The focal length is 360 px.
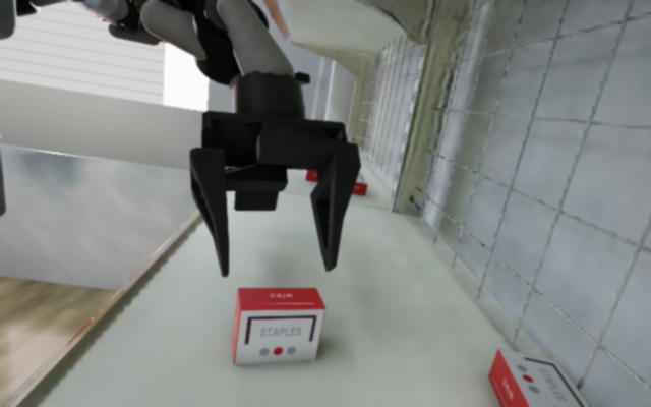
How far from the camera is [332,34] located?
3.576 feet

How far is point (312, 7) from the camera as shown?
31.79 inches

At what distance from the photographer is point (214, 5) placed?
0.275 m

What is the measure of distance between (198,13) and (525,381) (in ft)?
1.097

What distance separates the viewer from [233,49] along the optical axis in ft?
0.904

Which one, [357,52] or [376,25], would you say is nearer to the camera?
[376,25]

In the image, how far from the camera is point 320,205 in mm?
290

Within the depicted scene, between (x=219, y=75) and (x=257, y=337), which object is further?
(x=219, y=75)

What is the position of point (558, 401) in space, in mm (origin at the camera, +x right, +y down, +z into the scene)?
(131, 111, 202)

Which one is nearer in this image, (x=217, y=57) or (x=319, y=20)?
(x=217, y=57)

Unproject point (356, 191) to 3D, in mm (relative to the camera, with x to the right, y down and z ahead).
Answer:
(59, -22, 684)

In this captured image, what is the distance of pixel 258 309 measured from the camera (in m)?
0.211

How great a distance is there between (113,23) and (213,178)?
0.823 meters

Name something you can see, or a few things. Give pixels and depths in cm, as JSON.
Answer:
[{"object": "red white box", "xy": [291, 337], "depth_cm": 22.4}]

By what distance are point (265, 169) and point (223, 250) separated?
84 millimetres

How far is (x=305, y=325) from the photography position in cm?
22.4

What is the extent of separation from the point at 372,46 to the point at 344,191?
108.0 centimetres

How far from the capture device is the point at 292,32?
1168 mm
